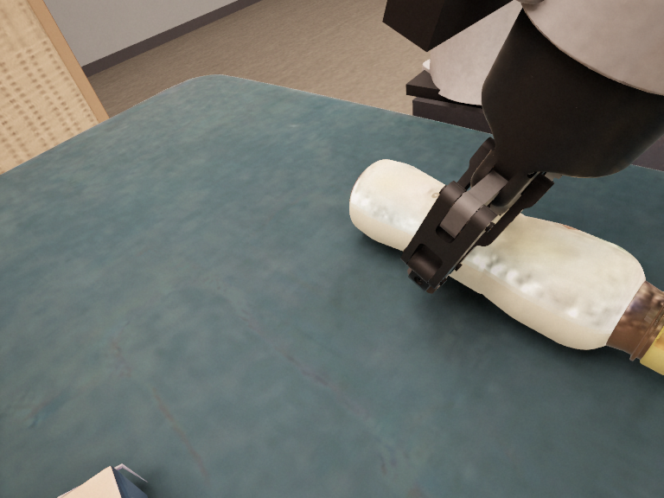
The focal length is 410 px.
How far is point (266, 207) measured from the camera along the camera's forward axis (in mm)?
393

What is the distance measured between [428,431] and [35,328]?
1.005 ft

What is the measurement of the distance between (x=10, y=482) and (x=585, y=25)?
1.161 ft

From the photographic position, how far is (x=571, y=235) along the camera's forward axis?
22.6cm

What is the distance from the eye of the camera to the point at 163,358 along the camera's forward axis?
0.286 metres

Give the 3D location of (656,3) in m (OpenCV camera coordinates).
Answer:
(0.088, -0.066, 0.111)

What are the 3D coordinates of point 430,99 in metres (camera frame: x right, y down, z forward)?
(0.120, -0.183, 0.502)

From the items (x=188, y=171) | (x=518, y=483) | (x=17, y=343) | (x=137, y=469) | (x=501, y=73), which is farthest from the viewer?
(x=188, y=171)

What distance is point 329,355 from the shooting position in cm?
26.8

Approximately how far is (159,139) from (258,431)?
1.395ft

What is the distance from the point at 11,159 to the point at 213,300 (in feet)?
2.402

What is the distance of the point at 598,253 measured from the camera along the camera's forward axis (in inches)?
8.42

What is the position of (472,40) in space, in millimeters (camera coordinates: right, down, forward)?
(147, -218, 429)

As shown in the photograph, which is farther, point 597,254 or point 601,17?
point 597,254

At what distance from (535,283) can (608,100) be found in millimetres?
108

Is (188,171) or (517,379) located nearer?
(517,379)

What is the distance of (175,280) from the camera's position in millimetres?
340

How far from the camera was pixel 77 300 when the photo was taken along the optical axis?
341mm

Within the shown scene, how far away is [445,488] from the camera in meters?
0.205

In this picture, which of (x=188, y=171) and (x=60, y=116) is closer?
(x=188, y=171)

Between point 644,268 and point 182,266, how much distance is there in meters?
0.347

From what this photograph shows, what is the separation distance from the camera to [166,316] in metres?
0.313

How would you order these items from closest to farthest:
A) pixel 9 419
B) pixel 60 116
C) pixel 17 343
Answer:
1. pixel 9 419
2. pixel 17 343
3. pixel 60 116
